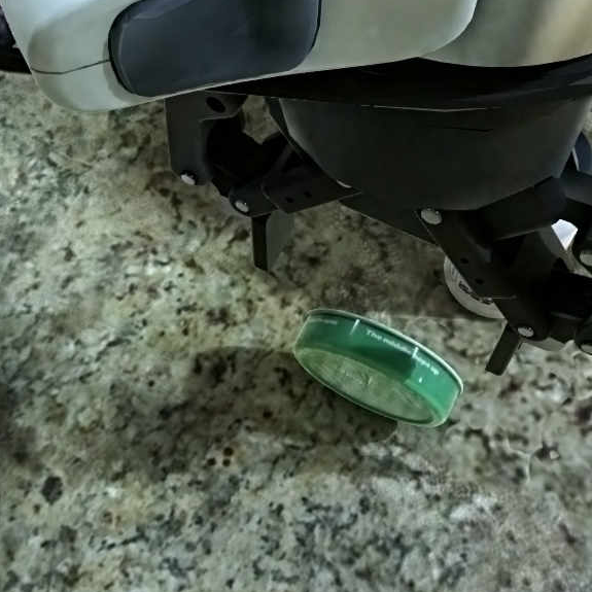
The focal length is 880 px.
Seen from the camera, the green lid near (344, 357) lies at a depth of 346 mm.
The Euclidean distance from the point at (59, 300) to the green lid near (344, 357) measures 159 mm.
Depth-wise, of the point at (257, 252) and the point at (362, 565), the nearer is the point at (257, 252).
The range from the camera to the point at (138, 344) is 420 mm.
The estimated distance from the point at (362, 565) to the point at (26, 130) is 283 mm.
